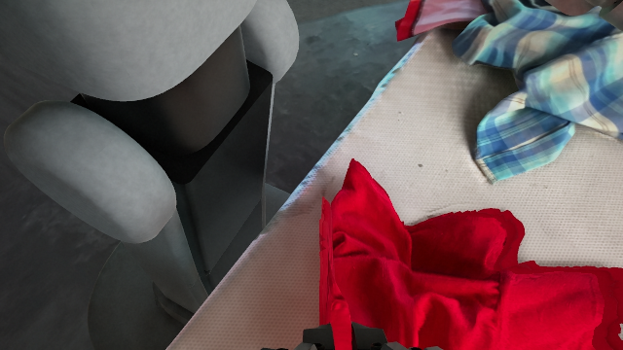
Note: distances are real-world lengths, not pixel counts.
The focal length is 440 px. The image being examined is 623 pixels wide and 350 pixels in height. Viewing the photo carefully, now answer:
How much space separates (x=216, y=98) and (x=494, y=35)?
36.8 centimetres

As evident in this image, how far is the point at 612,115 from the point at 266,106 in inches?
15.55

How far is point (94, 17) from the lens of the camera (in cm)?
23.4

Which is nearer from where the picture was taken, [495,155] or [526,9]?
[495,155]

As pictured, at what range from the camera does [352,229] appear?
0.392 meters

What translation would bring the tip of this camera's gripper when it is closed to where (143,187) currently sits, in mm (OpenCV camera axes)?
(-142, -68, 106)

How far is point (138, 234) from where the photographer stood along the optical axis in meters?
0.353

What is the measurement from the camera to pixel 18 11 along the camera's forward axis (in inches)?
9.44

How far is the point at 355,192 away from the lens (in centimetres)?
41.8

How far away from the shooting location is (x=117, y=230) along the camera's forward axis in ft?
1.173

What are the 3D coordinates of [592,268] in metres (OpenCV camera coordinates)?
(0.269, 0.090, 0.417)

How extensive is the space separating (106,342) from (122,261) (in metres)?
0.178

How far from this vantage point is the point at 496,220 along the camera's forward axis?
45.1cm

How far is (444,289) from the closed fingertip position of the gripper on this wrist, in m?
0.213

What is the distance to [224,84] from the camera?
0.374m

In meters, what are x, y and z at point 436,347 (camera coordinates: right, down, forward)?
(0.041, 0.056, 0.143)

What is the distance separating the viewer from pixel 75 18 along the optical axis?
23.3 cm

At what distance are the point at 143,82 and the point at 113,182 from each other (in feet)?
0.264

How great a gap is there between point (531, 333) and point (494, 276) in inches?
2.23

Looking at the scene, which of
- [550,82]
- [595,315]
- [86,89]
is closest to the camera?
[86,89]

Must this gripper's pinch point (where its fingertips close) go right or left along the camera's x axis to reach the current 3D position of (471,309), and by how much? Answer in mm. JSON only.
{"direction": "right", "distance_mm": 131}

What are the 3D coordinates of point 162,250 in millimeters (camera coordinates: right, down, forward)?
(-174, 88, 508)

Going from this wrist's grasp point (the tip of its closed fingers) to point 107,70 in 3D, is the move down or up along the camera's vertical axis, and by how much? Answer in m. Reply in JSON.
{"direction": "up", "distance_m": 0.141}

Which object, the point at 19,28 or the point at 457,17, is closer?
the point at 19,28

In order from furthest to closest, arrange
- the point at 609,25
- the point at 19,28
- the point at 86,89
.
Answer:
the point at 609,25 > the point at 86,89 > the point at 19,28

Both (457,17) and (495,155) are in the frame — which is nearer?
(495,155)

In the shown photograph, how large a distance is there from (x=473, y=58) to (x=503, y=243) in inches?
10.24
